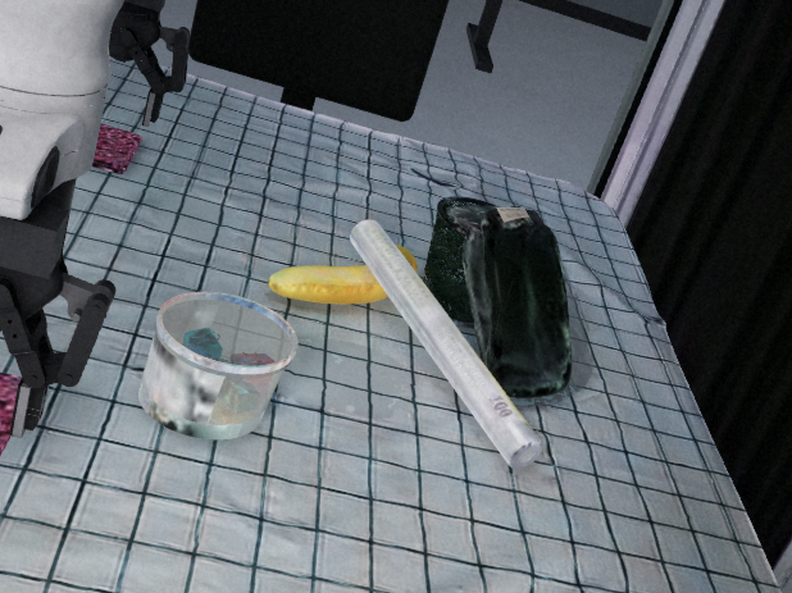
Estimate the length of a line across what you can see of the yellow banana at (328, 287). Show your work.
Actual span ≈ 3.4 cm
Opposite edges: (328, 266), (328, 303)
Apparent span = 303 - 266 = 37 px
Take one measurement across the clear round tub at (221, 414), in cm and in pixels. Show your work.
Actual span ≈ 9.1 cm
Opposite edges: (142, 376), (265, 411)
Apparent span = sqrt((265 - 142)^2 + (411 - 376)^2) = 128 px
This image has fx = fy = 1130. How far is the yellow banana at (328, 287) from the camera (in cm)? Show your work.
Depth = focal length * actual span / apparent span = 1130 * 3.4 / 37 = 103.8 cm
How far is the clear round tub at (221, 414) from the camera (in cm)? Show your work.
Depth = focal length * actual span / apparent span = 1130 * 9.1 / 128 = 80.3 cm
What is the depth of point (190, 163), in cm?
121.4
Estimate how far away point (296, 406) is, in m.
0.884
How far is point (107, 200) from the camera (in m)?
1.080
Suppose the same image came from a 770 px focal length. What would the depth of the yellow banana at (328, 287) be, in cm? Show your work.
Depth = focal length * actual span / apparent span = 770 * 3.4 / 37 = 70.8 cm
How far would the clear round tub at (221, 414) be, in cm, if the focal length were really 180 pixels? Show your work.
Depth = focal length * actual span / apparent span = 180 * 9.1 / 128 = 12.8 cm
